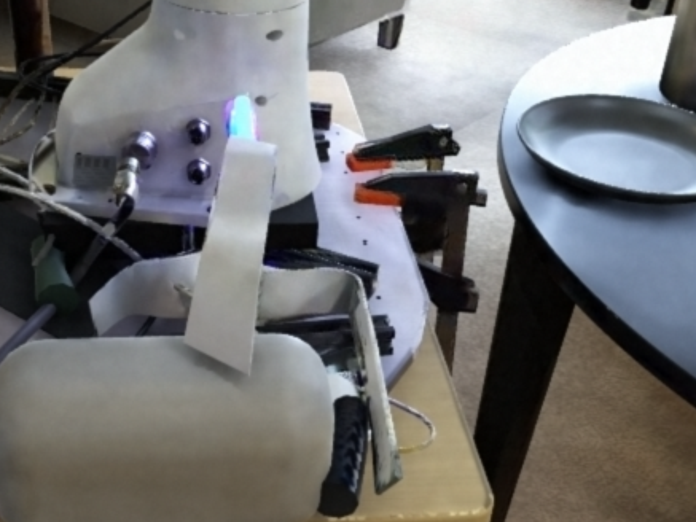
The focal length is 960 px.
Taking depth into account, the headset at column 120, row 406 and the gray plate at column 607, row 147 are 22.9 inches apart.
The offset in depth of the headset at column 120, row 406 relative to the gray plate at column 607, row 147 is -17.4 inches.
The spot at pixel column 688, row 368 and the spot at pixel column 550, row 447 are 42.2 inches apart.
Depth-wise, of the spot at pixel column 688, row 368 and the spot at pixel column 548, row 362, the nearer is the spot at pixel column 688, row 368.
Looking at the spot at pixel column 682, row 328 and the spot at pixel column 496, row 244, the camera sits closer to the spot at pixel column 682, row 328.
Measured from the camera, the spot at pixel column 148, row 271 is 24.1 inches away.
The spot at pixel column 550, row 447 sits 64.7 inches from the camera.
